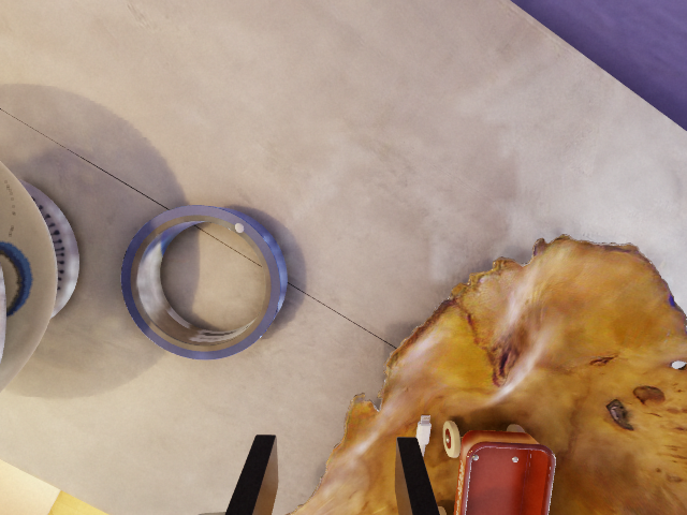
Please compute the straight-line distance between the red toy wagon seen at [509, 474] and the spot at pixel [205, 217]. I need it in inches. ~9.5 in
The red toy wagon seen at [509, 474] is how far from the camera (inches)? ~7.6 in
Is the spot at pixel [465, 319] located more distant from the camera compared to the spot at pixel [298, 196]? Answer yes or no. no
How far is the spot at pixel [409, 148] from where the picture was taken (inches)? ~7.9 in
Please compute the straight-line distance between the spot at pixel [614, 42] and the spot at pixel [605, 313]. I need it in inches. ~6.8 in
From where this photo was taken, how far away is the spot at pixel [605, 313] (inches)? ~7.1 in
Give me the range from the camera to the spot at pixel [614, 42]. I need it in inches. ~7.9 in
